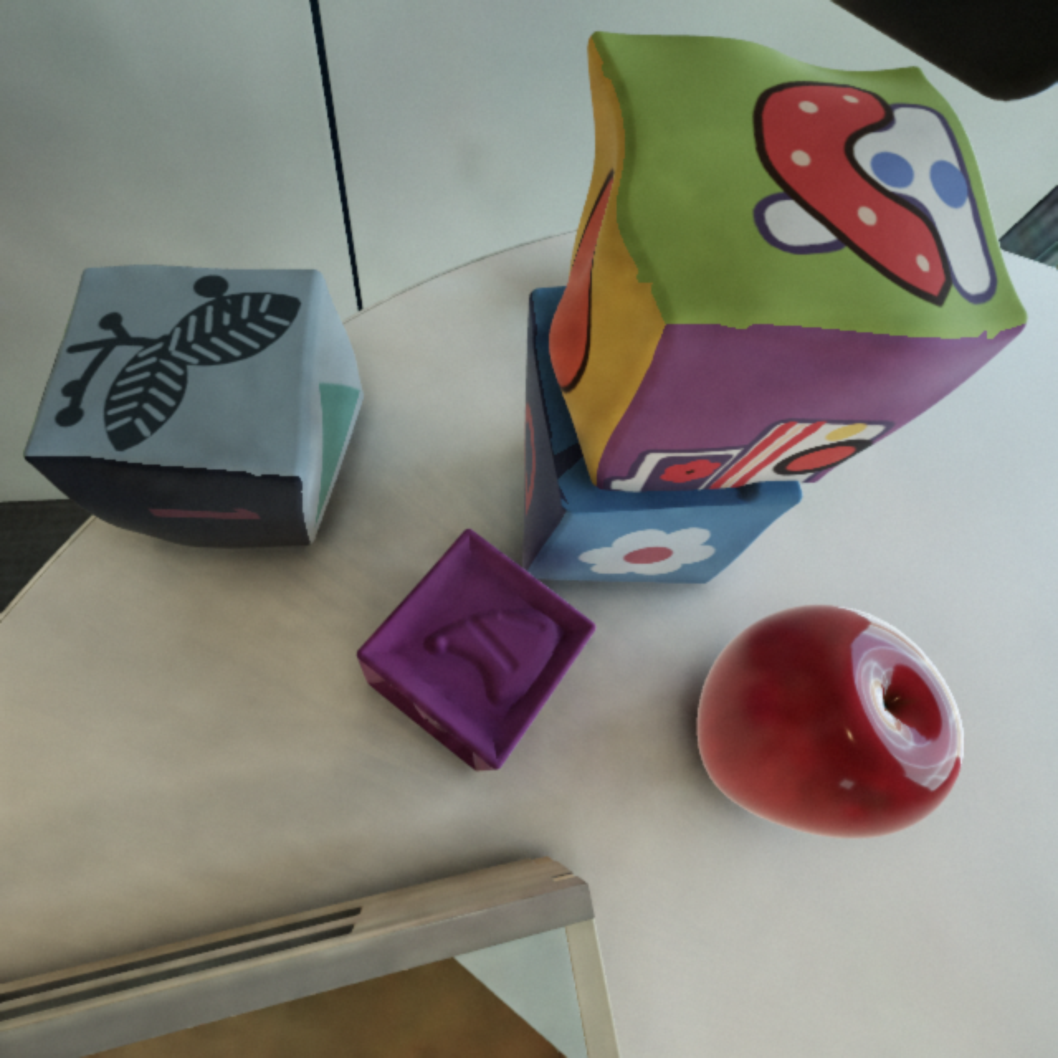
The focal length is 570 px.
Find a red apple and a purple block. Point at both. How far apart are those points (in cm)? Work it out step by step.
Red apple: pixel (769, 731), depth ≈ 17.6 cm
Purple block: pixel (486, 675), depth ≈ 17.4 cm
Offset in the image plane ≈ 8.8 cm
Depth offset = 17.6 - 17.4 = 0.2 cm
Straight-line distance = √(offset in the image plane² + depth offset²) = √(8.8² + 0.2²) = 8.8 cm
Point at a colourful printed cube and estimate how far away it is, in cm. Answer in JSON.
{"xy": [779, 205], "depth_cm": 10.8}
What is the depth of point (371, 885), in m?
0.192
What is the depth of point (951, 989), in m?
0.209
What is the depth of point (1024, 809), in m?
0.240
